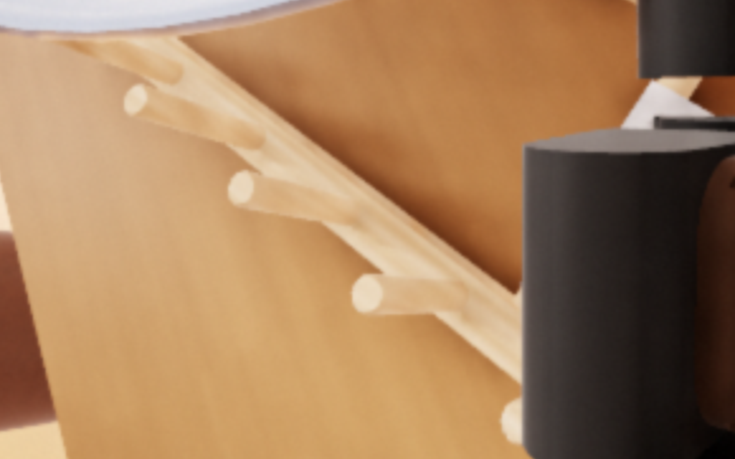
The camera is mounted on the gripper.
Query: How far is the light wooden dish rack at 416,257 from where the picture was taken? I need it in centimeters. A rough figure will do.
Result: 21 centimetres
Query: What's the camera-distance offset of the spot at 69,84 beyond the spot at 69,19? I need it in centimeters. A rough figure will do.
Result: 22 centimetres
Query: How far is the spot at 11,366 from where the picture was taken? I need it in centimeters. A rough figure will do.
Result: 61 centimetres
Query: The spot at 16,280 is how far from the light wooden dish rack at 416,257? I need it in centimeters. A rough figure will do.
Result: 48 centimetres
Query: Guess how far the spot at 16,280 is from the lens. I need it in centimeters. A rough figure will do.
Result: 62 centimetres
